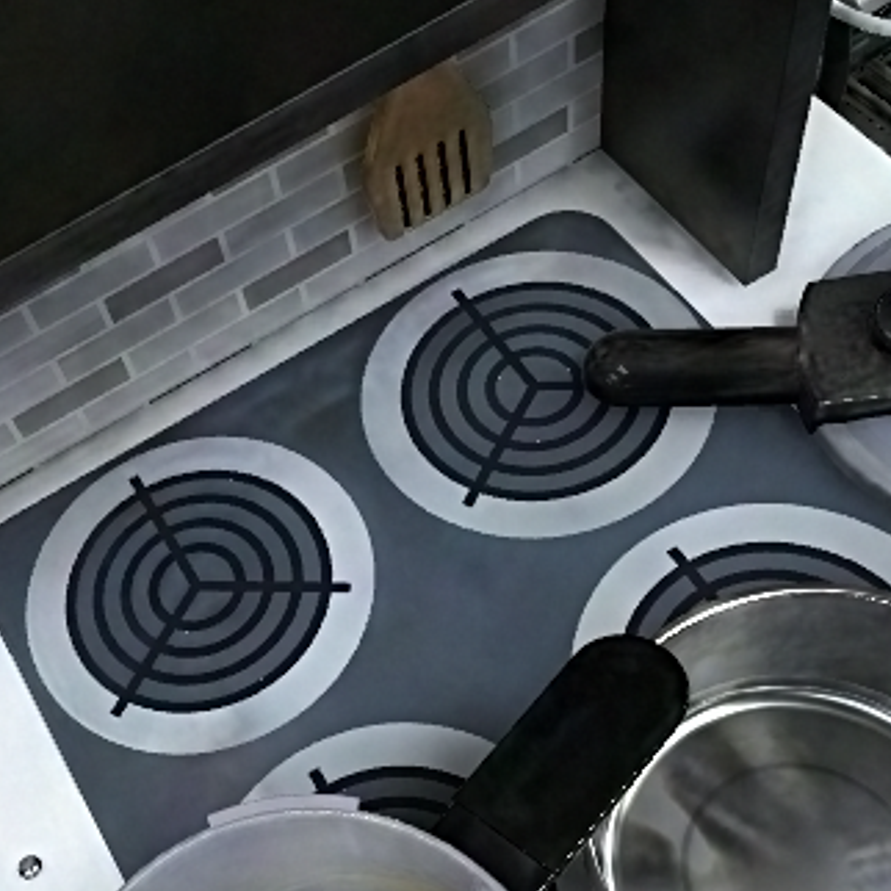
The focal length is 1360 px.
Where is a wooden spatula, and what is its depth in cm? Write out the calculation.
Location: (438, 123)
Edges: (362, 182), (489, 110)
Apparent size = sqrt((489 - 362)**2 + (182 - 110)**2) = 146 px
Actual size ~ 4.8 cm
Distance = focal length * actual size / apparent size = 1360 * 4.8 / 146 = 44.7 cm
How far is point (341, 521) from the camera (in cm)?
45.3
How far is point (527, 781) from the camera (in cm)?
31.8
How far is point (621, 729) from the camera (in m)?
0.32
